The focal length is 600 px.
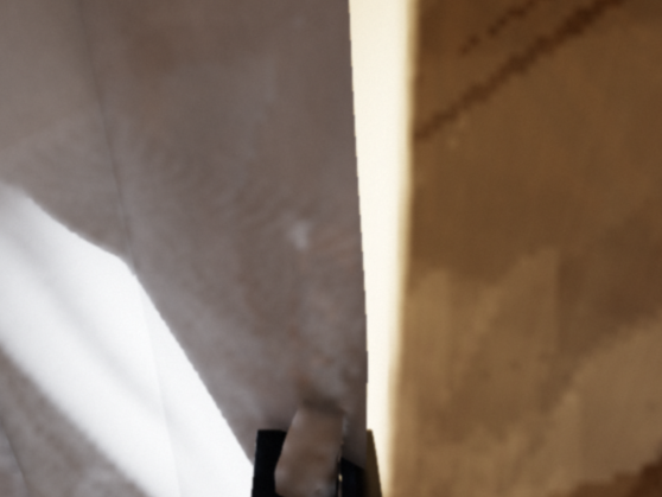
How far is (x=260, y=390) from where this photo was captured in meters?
0.11

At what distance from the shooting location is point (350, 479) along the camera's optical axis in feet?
0.33

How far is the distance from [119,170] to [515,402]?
105 millimetres

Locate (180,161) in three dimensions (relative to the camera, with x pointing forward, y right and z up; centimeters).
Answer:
(10.0, -2.4, 1.4)

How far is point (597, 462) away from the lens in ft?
0.50

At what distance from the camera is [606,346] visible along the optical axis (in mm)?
137

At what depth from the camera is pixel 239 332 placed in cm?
10.8

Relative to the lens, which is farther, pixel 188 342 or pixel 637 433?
pixel 637 433

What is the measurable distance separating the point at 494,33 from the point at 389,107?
0.02 metres

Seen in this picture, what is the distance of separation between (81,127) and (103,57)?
1.5 cm

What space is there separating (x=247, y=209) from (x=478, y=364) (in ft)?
0.25

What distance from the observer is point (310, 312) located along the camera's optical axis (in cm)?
9.4

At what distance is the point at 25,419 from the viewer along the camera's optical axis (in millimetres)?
156

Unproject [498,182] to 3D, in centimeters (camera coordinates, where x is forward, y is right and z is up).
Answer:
(12.2, 3.3, 1.2)

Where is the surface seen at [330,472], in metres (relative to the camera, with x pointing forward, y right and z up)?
(0.098, 0.000, -0.038)

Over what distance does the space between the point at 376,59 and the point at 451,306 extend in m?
0.05

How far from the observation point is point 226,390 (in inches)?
4.68

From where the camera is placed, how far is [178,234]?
4.26 inches
